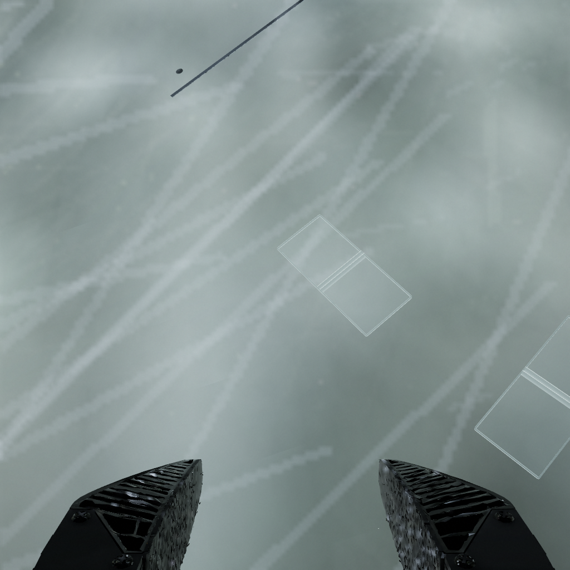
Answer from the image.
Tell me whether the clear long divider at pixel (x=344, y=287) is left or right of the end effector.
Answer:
Right
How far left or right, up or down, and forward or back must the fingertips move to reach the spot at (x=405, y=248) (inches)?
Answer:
3.7 inches to the right, 2.2 inches up, 10.5 inches forward
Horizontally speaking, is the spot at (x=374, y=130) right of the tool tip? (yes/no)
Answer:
Yes
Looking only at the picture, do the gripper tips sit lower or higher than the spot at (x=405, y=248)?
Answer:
Lower
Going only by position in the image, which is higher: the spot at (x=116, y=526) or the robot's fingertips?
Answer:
The robot's fingertips
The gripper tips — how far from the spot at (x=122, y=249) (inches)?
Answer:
14.1 inches
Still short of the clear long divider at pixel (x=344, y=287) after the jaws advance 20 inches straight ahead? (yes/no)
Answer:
No
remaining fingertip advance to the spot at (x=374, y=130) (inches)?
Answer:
13.8 inches
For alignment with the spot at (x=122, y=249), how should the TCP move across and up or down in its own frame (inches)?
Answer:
5.8 inches to the left, 2.0 inches up
